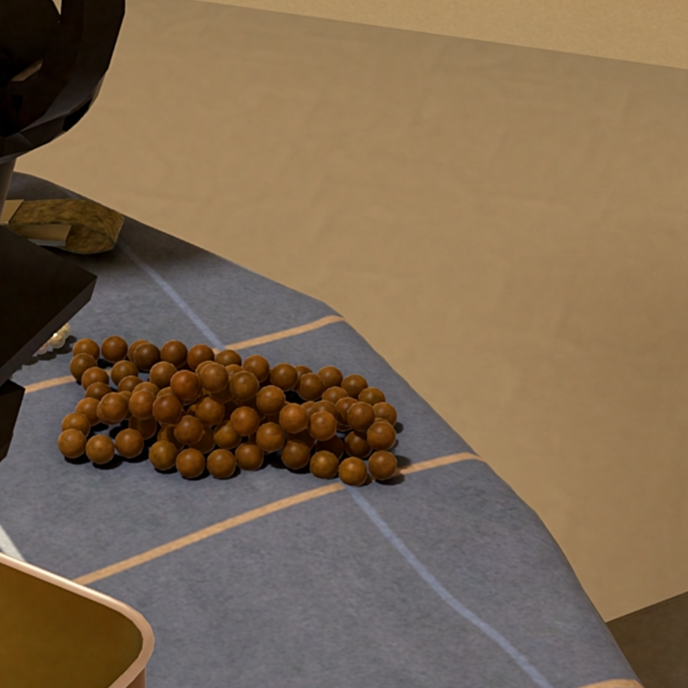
Which one is deeper in the image, the brown bead necklace at (265,424) or the point at (63,261)?
The brown bead necklace at (265,424)

How far away from the viewer does the point at (123,447) sit? A rough figure will do.
Approx. 66 centimeters

What's the camera depth reading for the point at (365,639)? A rough figure will do.
Approx. 60 centimeters

how much behind the point at (8,410) is the point at (640,639)
A rough figure will do.
Approx. 79 centimeters

How far is the point at (534,525) from me, looking through this camera? A rough figure will do.
Approx. 65 centimeters

